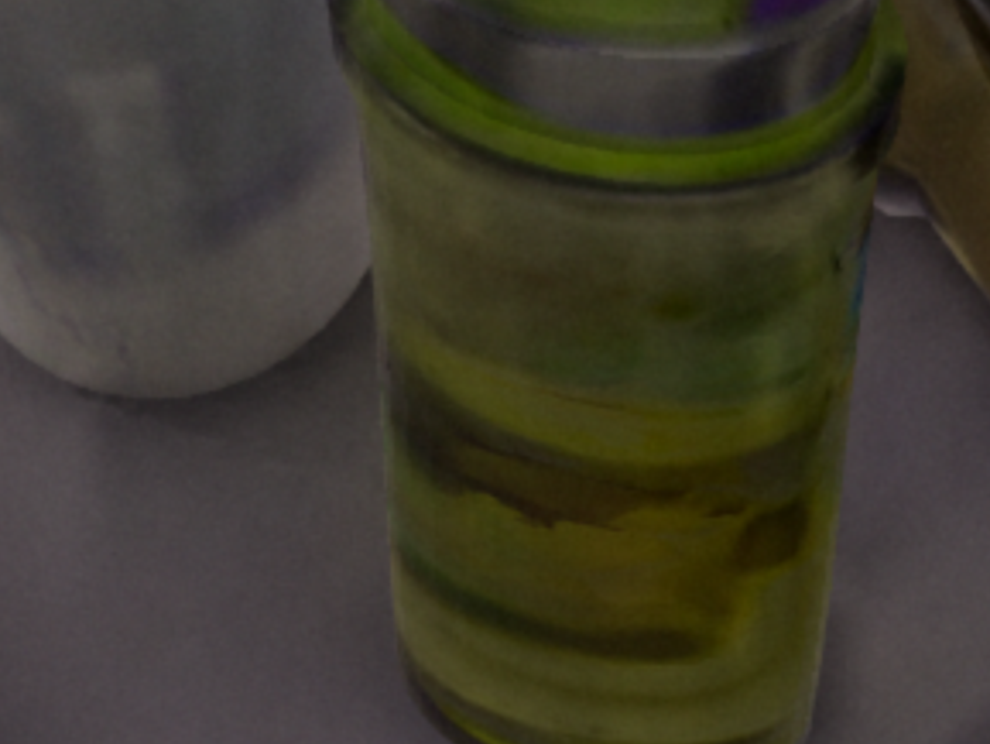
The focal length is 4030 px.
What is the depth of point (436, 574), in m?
0.654
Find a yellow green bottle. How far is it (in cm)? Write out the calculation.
Pixel: (645, 444)
Opposite edges: (377, 358), (856, 358)
Size in the image = 856 − 377 = 479 px
Actual size ≈ 7.4 cm
Depth = focal length × actual size ÷ size in the image = 4030 × 7.4 ÷ 479 = 62.3 cm
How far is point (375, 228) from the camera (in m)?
0.580
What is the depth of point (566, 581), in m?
0.631
